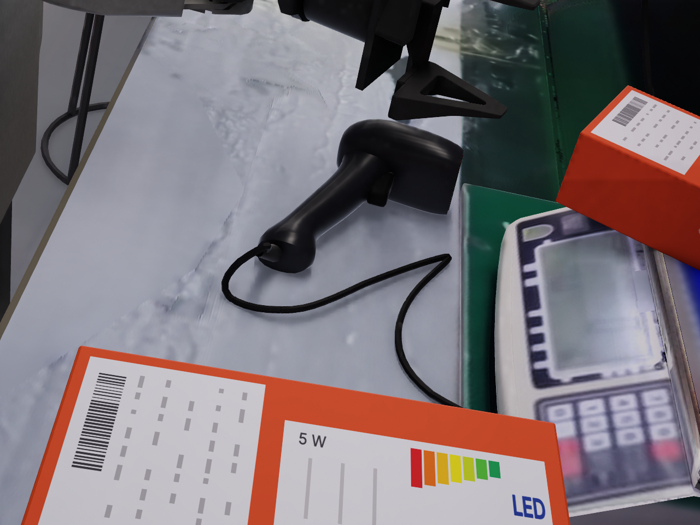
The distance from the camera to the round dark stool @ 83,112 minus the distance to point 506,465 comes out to 1642 millimetres.
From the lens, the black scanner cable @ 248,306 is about 818 millimetres away.
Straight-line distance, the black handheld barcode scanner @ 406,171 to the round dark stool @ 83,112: 1274 millimetres.
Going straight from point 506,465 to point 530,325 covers 343 millimetres.
